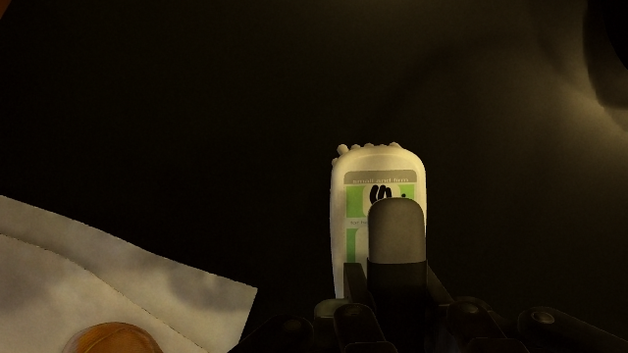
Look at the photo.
Query: closest to cam between the spot at (395, 150) and the spot at (104, 31)?
Result: Looks like the spot at (395, 150).
Query: how far between the spot at (398, 192) and the spot at (428, 206)
Result: About 3.9 inches, straight-line.
Query: In terms of depth, which comes first from the camera: the spot at (428, 206) or the spot at (355, 281)?
Result: The spot at (355, 281) is nearer.
Query: Give me the range from the camera to the spot at (395, 120).
Result: 9.9 inches, roughly.
Query: Let me know the depth of the spot at (398, 192).
Result: Approximately 6.6 inches.
